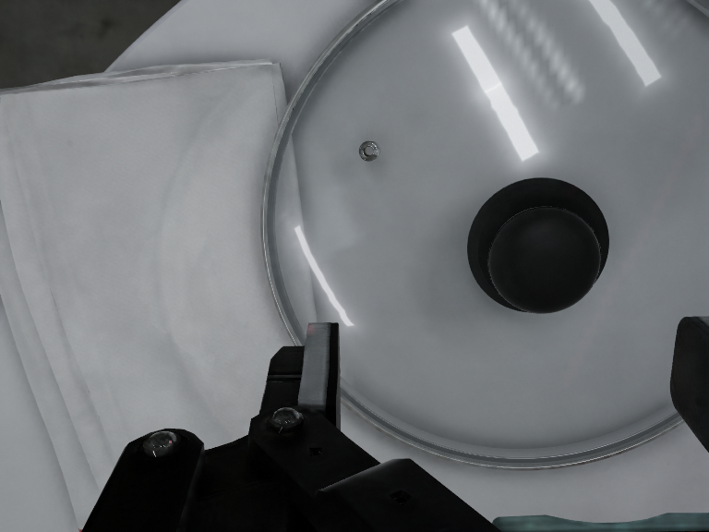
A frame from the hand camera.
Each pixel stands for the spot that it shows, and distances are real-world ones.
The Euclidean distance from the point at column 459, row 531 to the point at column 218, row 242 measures 0.29 m.
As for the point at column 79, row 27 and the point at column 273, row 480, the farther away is the point at column 79, row 27.
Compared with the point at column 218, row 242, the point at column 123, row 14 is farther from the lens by 0.70 m.
